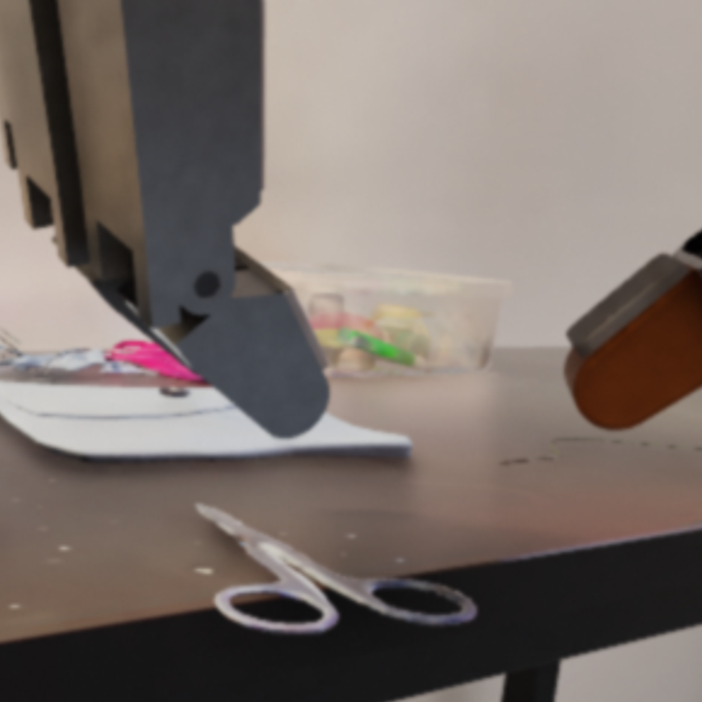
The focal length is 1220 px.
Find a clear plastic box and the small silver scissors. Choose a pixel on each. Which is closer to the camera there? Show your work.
Clear plastic box: at (419, 340), depth ≈ 66.1 cm
Small silver scissors: at (267, 548), depth ≈ 29.1 cm
Depths: 29.1 < 66.1
Closer to the camera: small silver scissors
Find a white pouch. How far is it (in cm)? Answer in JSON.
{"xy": [146, 427], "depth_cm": 43.5}
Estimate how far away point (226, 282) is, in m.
0.216
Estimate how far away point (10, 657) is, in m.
0.227
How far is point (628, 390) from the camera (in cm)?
22.5
